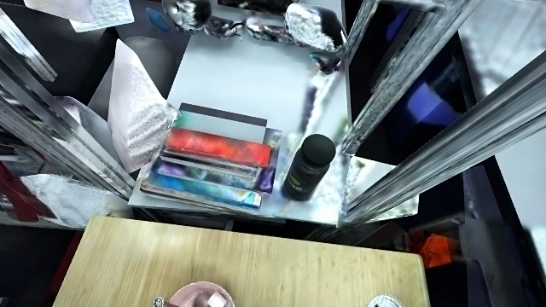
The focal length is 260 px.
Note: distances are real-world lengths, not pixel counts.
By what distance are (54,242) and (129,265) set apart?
100.5 cm

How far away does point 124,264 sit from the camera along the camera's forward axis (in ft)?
1.74

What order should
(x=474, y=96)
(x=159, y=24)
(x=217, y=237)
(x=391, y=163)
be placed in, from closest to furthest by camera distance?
(x=217, y=237)
(x=159, y=24)
(x=474, y=96)
(x=391, y=163)

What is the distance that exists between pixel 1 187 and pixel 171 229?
383 millimetres

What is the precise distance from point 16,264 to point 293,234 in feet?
4.14

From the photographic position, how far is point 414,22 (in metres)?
1.44

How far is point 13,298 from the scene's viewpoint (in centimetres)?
108.5

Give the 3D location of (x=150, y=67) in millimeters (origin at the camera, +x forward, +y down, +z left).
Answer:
(818, -273, 390)

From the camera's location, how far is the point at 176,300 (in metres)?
0.47

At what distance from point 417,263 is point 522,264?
36.0 centimetres

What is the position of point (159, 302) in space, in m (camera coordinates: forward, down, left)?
(0.414, 0.240, 0.182)

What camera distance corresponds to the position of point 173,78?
93.6 centimetres

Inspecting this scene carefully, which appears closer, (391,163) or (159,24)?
(159,24)

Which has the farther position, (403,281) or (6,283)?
(6,283)

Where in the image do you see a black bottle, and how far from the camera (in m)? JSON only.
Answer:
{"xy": [299, 188], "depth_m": 0.605}

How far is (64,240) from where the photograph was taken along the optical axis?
1.21m

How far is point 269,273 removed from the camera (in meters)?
0.55

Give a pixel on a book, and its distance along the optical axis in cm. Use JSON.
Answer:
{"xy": [161, 167], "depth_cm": 57.3}

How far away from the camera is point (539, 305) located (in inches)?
25.51
